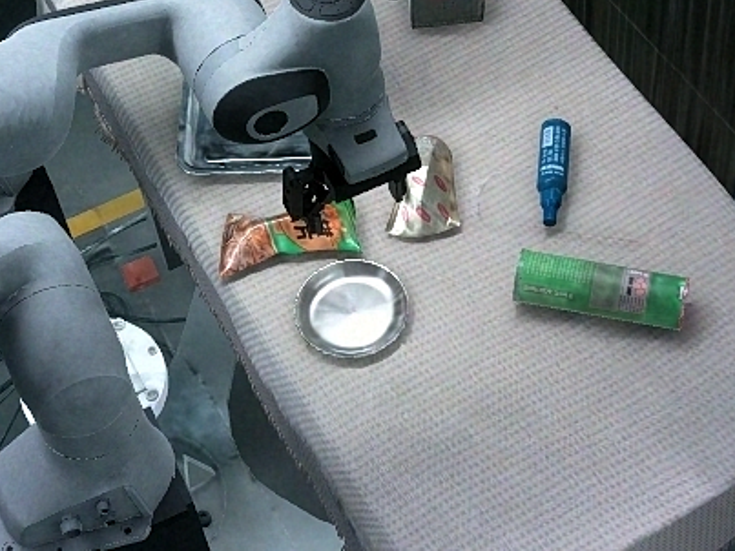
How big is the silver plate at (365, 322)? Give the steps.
Real span ≈ 13.9 cm
Edge pixels: (294, 308), (408, 308)
Span in pixels = 408 - 294 = 114 px
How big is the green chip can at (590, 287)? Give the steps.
Real span ≈ 19.6 cm
Edge pixels: (521, 275), (685, 304)
Span in pixels = √((685 - 521)² + (304 - 275)²) = 167 px
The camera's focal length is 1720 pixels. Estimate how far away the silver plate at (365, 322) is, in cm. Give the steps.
Depth = focal length · real span / span in pixels = 1720 · 13.9 / 114 = 209.7 cm
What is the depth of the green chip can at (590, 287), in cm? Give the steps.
Depth = focal length · real span / span in pixels = 1720 · 19.6 / 167 = 201.9 cm
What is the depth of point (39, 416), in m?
1.64
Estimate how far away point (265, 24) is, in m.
1.55
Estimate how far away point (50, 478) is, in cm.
187.3
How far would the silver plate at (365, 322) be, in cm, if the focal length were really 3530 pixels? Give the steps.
Depth = focal length · real span / span in pixels = 3530 · 13.9 / 114 = 430.4 cm
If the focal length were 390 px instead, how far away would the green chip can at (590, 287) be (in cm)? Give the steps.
Depth = focal length · real span / span in pixels = 390 · 19.6 / 167 = 45.8 cm
